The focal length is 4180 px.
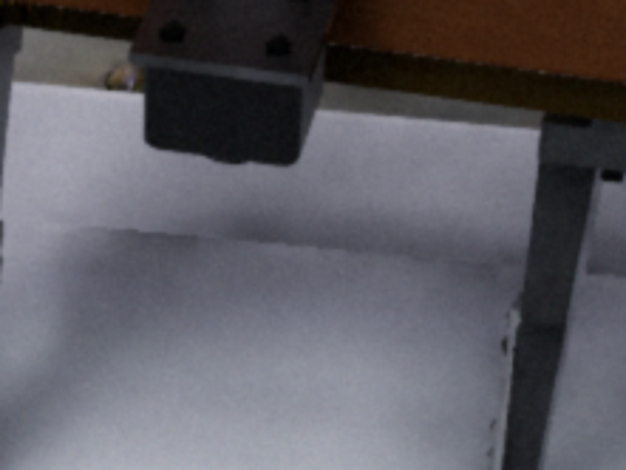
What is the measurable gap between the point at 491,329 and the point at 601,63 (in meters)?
0.096

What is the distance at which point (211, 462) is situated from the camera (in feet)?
2.279

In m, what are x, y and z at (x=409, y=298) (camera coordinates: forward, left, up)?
(0.728, -0.017, -0.011)

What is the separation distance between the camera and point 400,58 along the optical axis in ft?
2.124

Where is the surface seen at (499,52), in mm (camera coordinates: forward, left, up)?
(640, -29, 28)

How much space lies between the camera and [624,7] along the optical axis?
25.04 inches

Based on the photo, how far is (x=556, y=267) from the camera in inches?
25.74

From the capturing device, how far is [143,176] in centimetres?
76.6

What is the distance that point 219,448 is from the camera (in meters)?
0.697

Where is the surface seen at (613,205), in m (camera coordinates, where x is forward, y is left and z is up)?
(0.763, -0.055, 0.005)

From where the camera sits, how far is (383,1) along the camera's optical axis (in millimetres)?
642

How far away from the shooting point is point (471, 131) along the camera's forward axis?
78.1cm

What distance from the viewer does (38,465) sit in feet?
2.274

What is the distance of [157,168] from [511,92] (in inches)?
5.40
